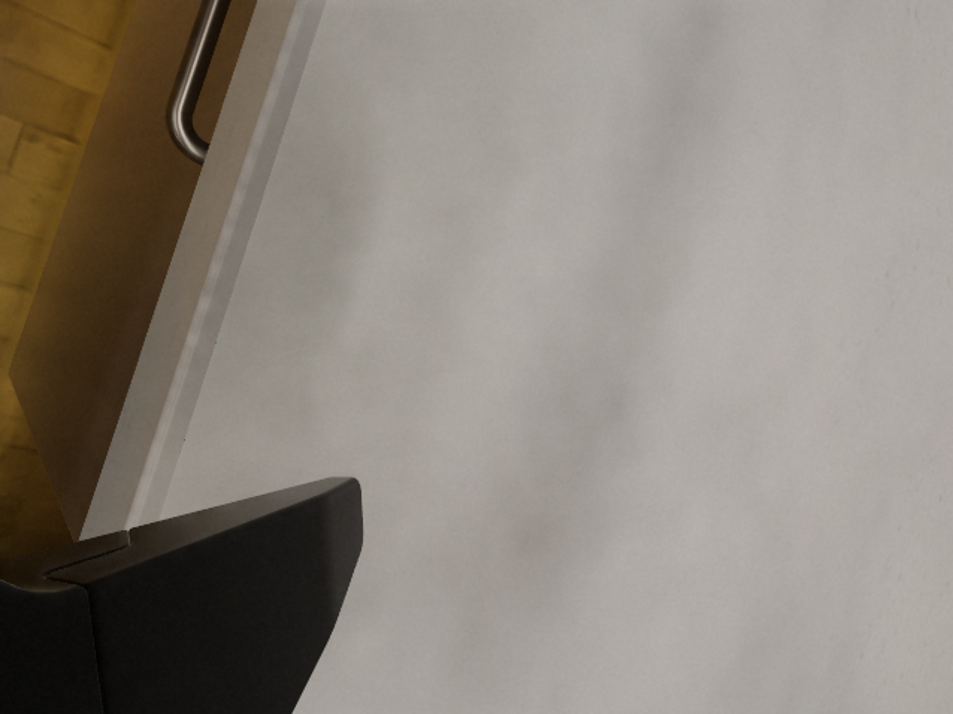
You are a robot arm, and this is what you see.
**Question:** How much further along its pointing direction must the tool tip go to reach the level of the surface at 171,163?
**Answer:** 29.4 cm

**Question:** In the picture from the camera on the wrist, what's the up/down difference between the surface at 359,583 and the gripper's direction line?
**Answer:** 4.1 cm down

**Question:** To get the tool pointing straight at the surface at 693,200, which way do I go and by how much?
**Answer:** 2.5 cm to the right; 4.9 cm up

**Question:** My fingers vs the surface at 359,583: how far apart, left to right?
**Answer:** 6.3 cm to the left

**Question:** Where along the depth axis is the surface at 693,200, counting from the camera?
**Answer:** 22.9 cm

**Question:** how much left or right till im lined up with the surface at 171,163
**Answer:** 22.4 cm to the left

